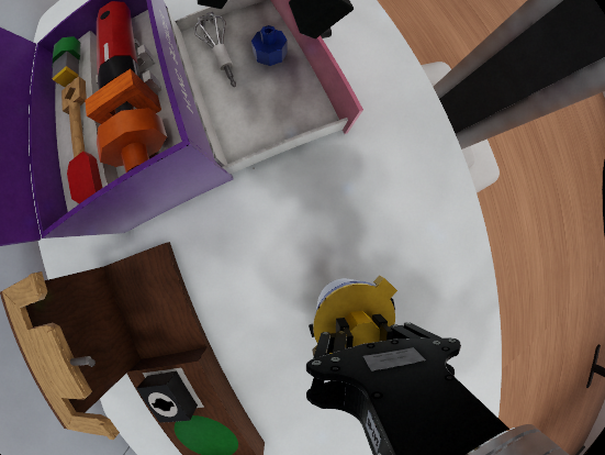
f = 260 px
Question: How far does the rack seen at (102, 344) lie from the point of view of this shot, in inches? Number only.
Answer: 7.2

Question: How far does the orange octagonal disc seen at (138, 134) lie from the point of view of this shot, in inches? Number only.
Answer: 5.4

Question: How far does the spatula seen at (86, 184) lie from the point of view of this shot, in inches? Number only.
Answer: 5.6

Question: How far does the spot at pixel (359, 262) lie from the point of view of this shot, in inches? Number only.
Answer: 10.0

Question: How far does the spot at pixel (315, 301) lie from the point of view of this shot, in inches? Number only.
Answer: 9.9

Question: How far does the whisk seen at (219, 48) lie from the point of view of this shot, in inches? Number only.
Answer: 8.4

